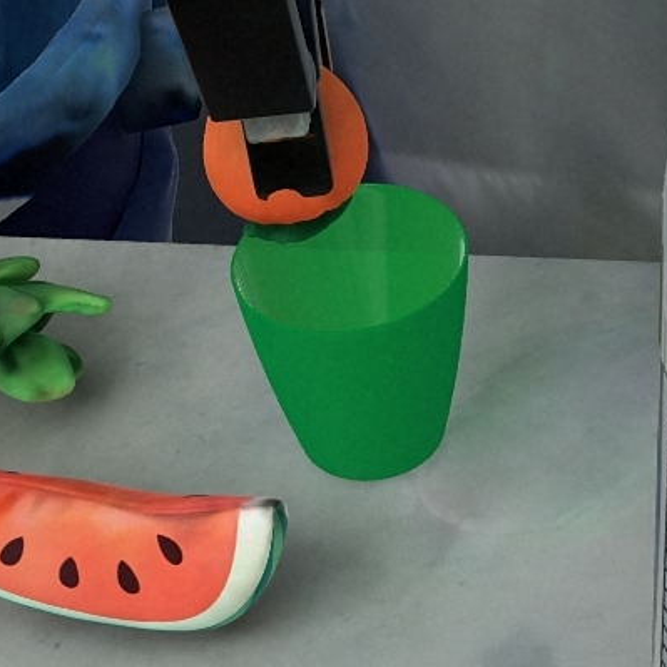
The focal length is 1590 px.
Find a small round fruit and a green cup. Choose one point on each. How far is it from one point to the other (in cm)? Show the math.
Small round fruit: at (231, 184), depth: about 45.9 cm
Green cup: at (365, 345), depth: about 49.2 cm
Offset in the image plane: about 6.1 cm
Depth offset = 49.2 - 45.9 = 3.3 cm
Straight-line distance = sqrt(offset in the image plane^2 + depth offset^2) = sqrt(6.1^2 + 3.3^2) = 6.9 cm
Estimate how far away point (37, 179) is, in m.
0.85
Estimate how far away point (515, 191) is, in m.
1.02
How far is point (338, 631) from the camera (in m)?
0.51
